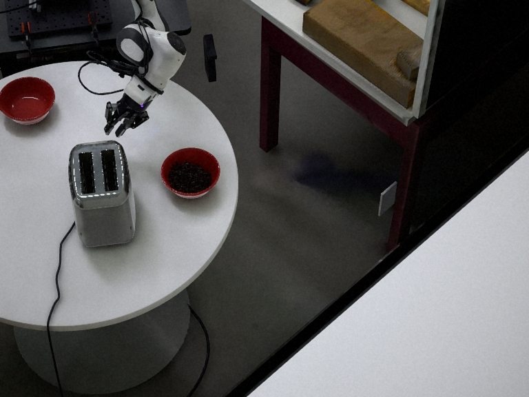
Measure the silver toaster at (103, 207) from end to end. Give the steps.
Physical size: about 27.6 cm
Edge pixels: (94, 142), (109, 244)
Apparent size = sqrt((109 - 94)^2 + (244 - 142)^2) = 103 px
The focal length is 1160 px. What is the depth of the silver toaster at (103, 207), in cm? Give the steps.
Distance from the camera = focal length * physical size / apparent size = 1160 * 27.6 / 103 = 310.8 cm
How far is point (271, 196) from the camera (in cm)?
416.2
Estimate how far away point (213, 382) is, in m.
3.726
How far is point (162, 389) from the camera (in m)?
3.710
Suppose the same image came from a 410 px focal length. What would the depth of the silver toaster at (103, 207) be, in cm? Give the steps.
Distance from the camera = focal length * physical size / apparent size = 410 * 27.6 / 103 = 109.9 cm
